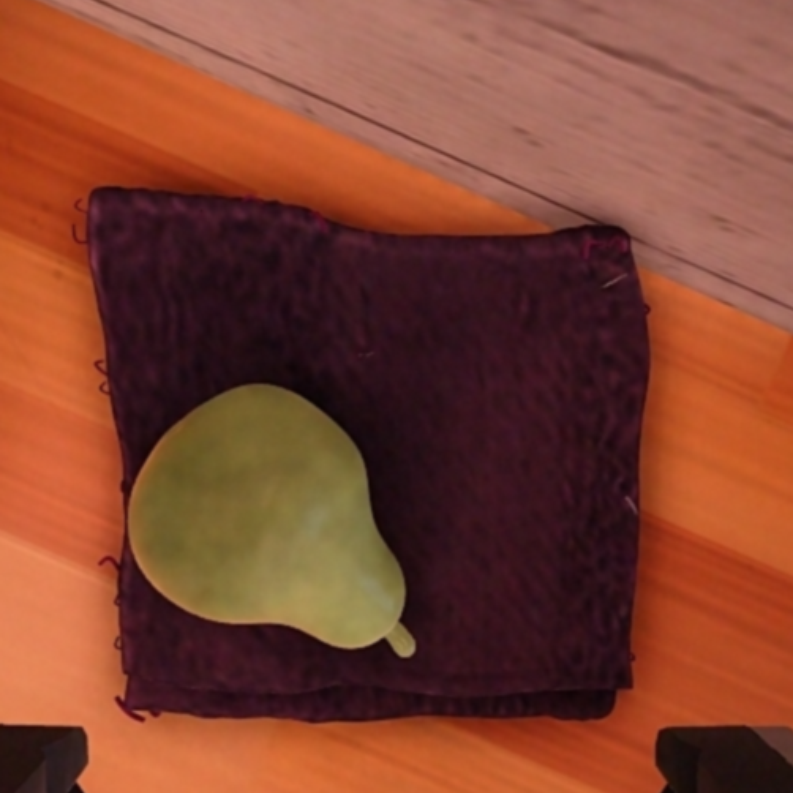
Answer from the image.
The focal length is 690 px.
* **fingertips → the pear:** 41 mm
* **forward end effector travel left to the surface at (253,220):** 47 mm
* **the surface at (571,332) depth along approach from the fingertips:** 49 mm
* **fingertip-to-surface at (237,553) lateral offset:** Left 18 mm
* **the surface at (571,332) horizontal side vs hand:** Right
